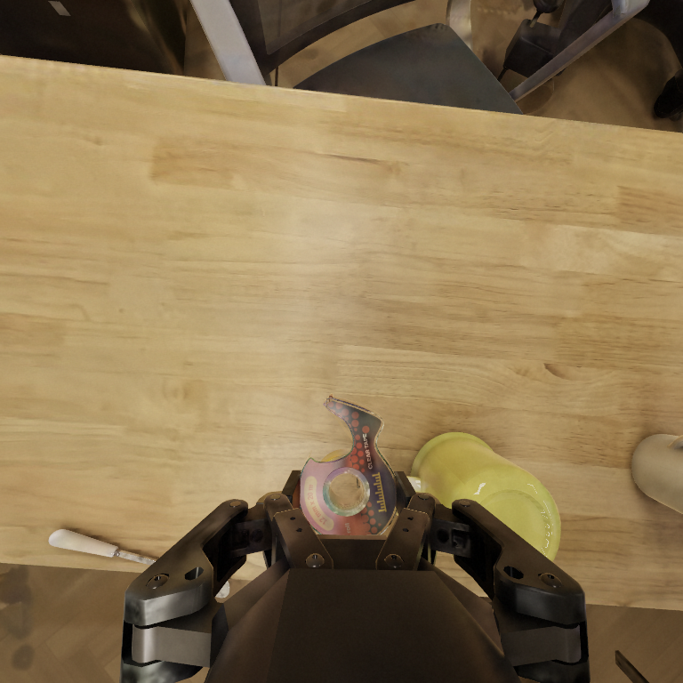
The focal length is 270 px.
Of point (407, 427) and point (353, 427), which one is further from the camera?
point (407, 427)

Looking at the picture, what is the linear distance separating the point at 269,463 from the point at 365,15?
804mm

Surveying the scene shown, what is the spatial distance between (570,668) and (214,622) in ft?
0.340

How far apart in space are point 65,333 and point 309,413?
0.259 m

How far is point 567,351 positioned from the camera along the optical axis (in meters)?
0.291

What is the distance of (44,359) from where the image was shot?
0.274 metres

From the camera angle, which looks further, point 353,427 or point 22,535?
point 22,535

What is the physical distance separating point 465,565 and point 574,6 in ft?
4.664

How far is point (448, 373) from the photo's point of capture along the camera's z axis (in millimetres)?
286

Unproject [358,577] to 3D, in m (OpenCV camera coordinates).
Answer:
(0.004, 0.052, 0.060)

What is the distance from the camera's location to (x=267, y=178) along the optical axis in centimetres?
29.2

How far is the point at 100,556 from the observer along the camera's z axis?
266mm

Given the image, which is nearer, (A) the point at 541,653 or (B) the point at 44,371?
(A) the point at 541,653

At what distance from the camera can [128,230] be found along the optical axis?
0.284 m

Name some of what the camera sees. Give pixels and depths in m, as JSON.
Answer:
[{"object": "spoon", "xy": [61, 540], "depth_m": 0.255}, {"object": "tape dispenser", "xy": [370, 463], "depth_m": 0.173}]

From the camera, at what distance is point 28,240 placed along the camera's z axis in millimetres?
280

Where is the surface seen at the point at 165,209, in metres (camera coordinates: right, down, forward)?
(-0.184, -0.138, 0.286)

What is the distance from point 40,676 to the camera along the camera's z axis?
2.866ft
